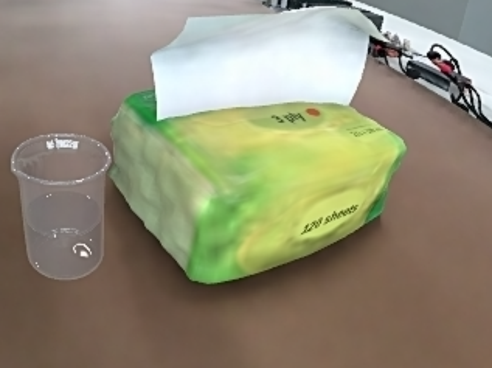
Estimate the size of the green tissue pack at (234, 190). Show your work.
Actual size: about 14.4 cm
Opposite edges: (113, 181), (384, 202)
Apparent size = sqrt((384 - 113)^2 + (202 - 181)^2) = 272 px
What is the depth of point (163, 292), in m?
0.170
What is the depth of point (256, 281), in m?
0.185
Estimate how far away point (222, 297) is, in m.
0.173
